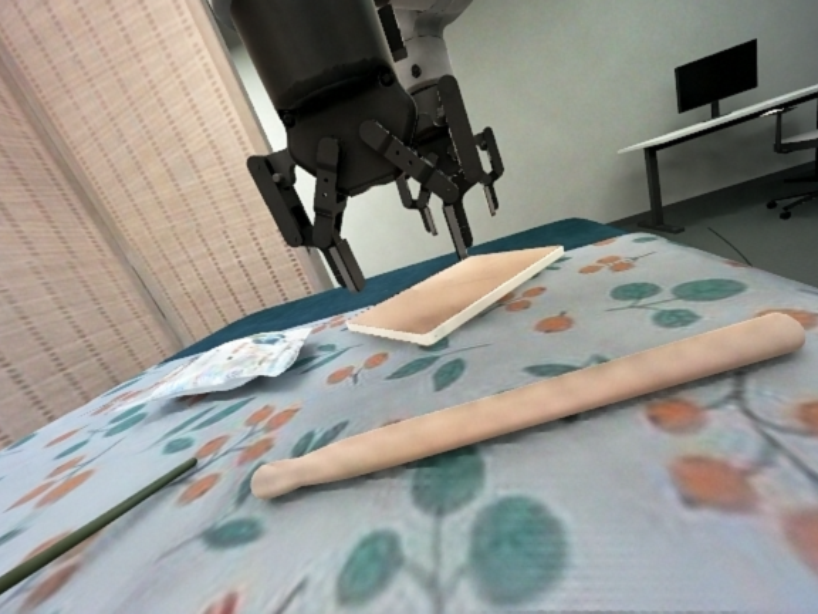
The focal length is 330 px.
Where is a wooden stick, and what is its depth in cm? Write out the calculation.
Pixel: (757, 341)
Edge pixels: (251, 485), (802, 326)
Size in pixels = √((802 - 251)² + (485 - 326)²) = 573 px
Real size ≈ 23.0 cm
Depth = focal length × real size / size in pixels = 330 × 23.0 / 573 = 13.2 cm
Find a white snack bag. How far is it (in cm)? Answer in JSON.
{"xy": [215, 374], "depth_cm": 27.3}
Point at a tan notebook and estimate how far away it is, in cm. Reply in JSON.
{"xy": [416, 307], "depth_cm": 31.8}
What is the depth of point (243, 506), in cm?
15.0
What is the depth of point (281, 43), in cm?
15.6
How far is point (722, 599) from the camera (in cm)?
7.3
